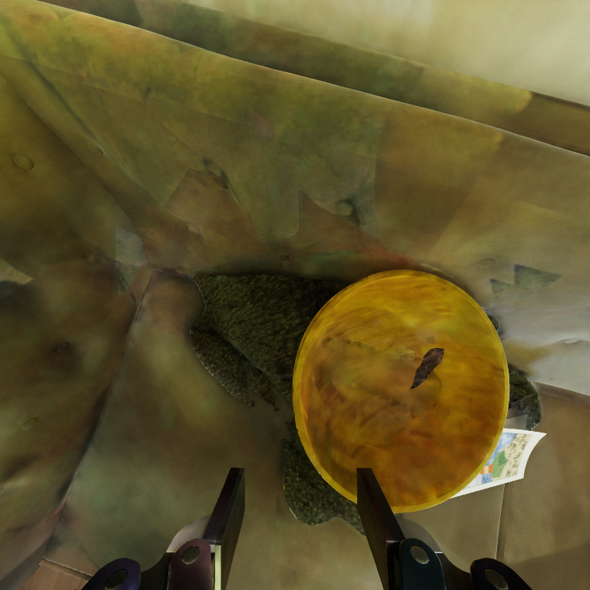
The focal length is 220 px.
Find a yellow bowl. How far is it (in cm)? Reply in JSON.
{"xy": [452, 427], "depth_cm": 31.5}
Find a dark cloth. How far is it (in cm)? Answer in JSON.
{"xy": [275, 313], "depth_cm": 37.4}
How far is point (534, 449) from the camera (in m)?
0.434
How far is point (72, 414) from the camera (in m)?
0.359
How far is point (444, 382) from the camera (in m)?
0.345
